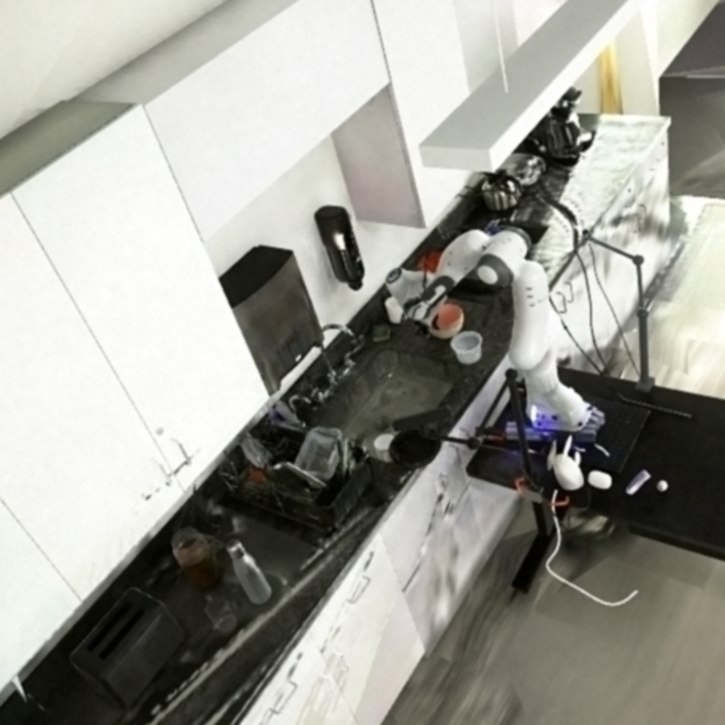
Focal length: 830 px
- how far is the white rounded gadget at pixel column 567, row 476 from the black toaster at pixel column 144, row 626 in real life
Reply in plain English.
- The distance is about 1.38 m.
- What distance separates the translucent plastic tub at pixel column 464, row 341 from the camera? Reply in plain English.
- Its depth is about 3.21 m.
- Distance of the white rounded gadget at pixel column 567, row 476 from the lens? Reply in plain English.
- 2.71 m.
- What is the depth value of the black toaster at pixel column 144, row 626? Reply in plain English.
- The camera is 2.39 m from the black toaster at pixel column 144, row 626.
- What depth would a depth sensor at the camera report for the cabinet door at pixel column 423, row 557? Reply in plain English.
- It's 3.02 m away.
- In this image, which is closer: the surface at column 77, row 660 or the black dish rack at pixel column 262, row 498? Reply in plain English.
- Looks like the surface at column 77, row 660.
